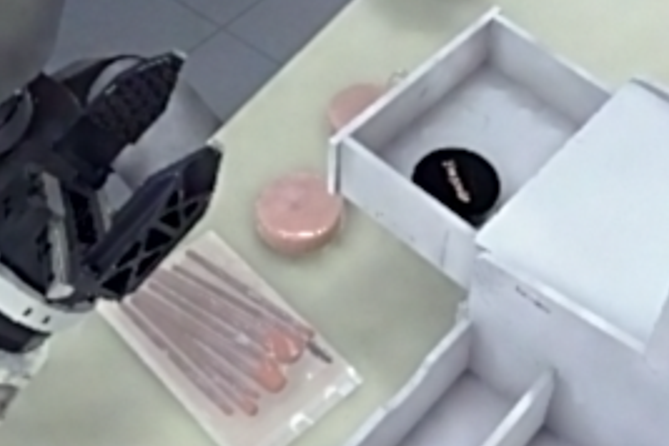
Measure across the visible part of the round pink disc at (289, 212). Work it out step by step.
True span ~ 5.4 cm
Edge pixels: (256, 212), (342, 212)
Apparent span = 342 - 256 = 86 px
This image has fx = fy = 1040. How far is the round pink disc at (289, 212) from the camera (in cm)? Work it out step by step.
Distance from the camera = focal length * true span / apparent span = 1040 * 5.4 / 86 = 65.3 cm
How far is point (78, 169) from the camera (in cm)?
50.0
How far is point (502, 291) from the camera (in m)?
0.529
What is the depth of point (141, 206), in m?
0.421
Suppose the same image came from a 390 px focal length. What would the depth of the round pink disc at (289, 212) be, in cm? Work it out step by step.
Distance from the camera = focal length * true span / apparent span = 390 * 5.4 / 86 = 24.5 cm
